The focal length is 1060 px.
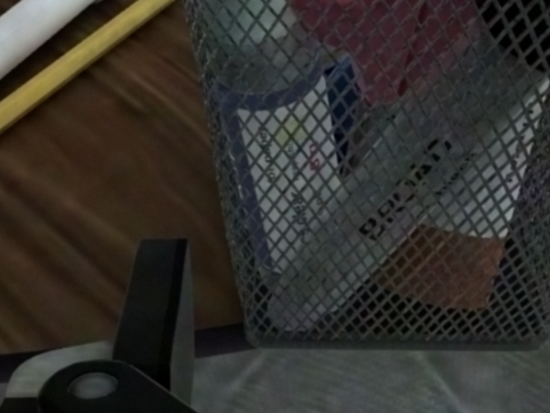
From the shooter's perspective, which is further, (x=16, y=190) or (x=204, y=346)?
(x=16, y=190)

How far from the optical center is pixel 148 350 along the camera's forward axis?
12.2 centimetres

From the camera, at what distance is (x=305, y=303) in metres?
0.224

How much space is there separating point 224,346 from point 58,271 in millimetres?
45

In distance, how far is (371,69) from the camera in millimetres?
195

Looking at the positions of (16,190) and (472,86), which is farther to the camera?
(16,190)

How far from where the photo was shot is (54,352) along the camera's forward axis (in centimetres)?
12.9

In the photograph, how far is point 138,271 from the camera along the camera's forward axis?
14.1 centimetres

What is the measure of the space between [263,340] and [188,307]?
0.089 m

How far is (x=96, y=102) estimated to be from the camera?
315 millimetres

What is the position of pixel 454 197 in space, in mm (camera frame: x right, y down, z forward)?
(34, -2, 198)

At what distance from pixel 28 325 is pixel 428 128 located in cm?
10.8

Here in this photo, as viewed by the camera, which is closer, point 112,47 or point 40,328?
point 40,328

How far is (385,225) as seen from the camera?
204 mm

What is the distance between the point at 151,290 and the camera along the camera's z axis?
0.137 meters

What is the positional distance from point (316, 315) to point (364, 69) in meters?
0.072

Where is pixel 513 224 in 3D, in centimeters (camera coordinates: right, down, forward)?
(6.0, 0.5, 26.6)
